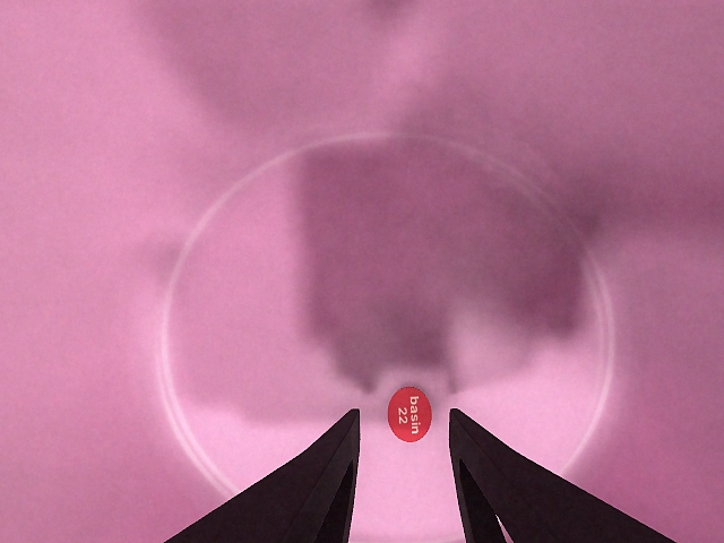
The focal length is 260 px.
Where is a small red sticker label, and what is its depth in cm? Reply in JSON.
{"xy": [414, 416], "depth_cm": 10.7}
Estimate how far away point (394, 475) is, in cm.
11.3
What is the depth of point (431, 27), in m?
0.058
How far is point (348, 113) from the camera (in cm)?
8.4
